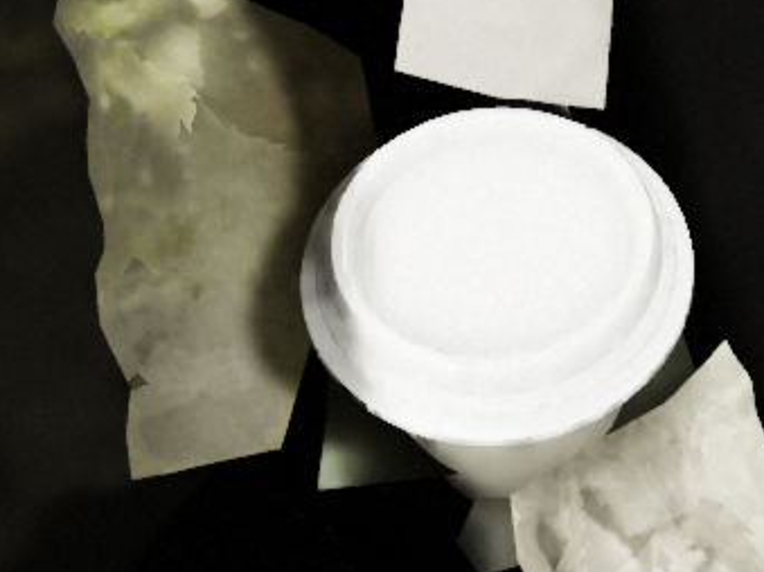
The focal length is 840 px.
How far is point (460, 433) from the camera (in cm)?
17.6
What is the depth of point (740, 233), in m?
0.346
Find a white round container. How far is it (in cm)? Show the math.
Pixel: (532, 242)
Endpoints: (378, 416), (618, 142)
Size in the image = √((618 - 378)² + (416 - 142)²) = 364 px
True size ≈ 8.7 cm
Depth = focal length · true size / size in the image = 840 · 8.7 / 364 = 20.1 cm
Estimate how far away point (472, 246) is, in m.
0.203
